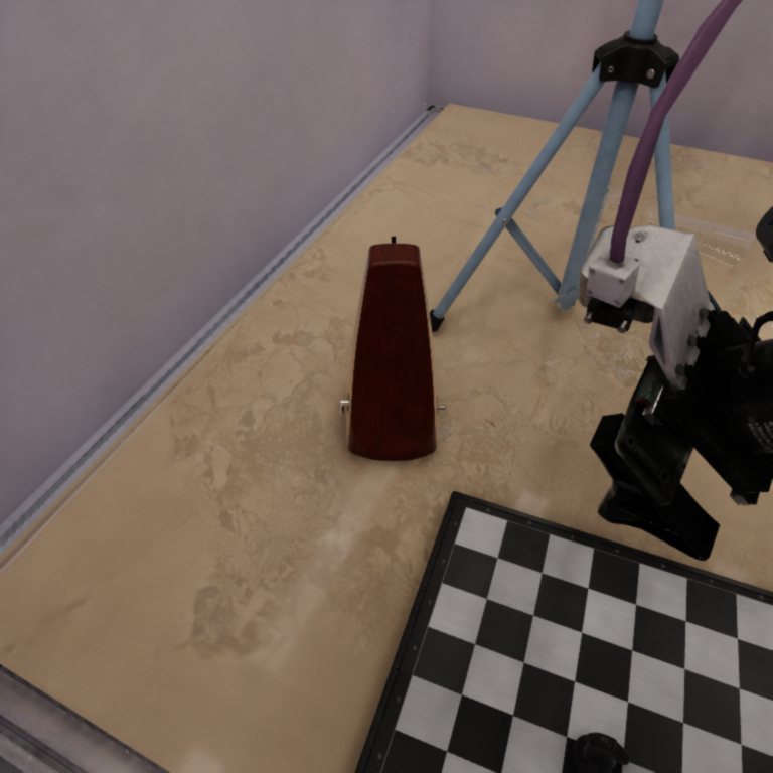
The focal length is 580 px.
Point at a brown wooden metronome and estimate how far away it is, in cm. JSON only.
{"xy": [388, 294], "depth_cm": 44.5}
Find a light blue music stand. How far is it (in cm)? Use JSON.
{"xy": [639, 47], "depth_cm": 46.2}
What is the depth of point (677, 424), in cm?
29.1
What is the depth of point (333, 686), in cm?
41.7
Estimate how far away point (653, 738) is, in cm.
37.5
